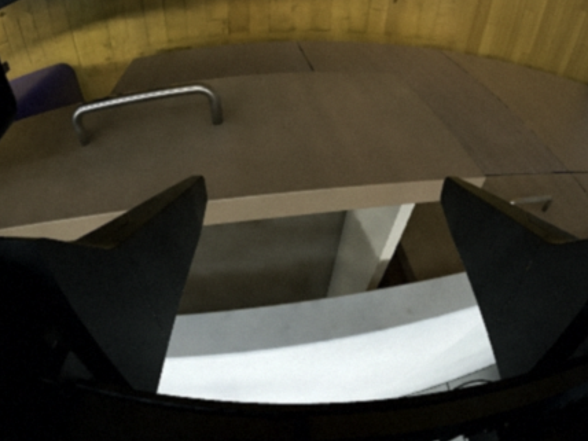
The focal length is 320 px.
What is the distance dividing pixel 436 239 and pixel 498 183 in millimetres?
178

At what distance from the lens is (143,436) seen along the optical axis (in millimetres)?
38

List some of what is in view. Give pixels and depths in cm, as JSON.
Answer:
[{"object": "cabinet door", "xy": [533, 92], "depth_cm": 69.8}]

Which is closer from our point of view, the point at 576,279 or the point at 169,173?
the point at 576,279

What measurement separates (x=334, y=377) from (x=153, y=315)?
32.0 centimetres

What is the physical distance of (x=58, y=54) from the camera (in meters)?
0.695

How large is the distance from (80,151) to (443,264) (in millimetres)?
350

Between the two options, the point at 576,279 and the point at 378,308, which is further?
the point at 378,308

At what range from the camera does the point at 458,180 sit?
101 mm

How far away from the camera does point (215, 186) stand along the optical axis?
169 millimetres

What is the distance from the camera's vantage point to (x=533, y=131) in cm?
53.7

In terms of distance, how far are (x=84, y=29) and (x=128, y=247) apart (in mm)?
992

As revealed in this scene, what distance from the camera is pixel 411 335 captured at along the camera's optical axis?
0.878 feet

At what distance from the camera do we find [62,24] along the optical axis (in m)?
0.632

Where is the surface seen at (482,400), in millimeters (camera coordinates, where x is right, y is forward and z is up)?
(24, 31, -22)

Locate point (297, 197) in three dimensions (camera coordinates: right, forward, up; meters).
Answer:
(0.002, 0.170, 0.012)

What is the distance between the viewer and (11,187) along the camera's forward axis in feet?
0.551

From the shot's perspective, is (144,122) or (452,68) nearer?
(144,122)
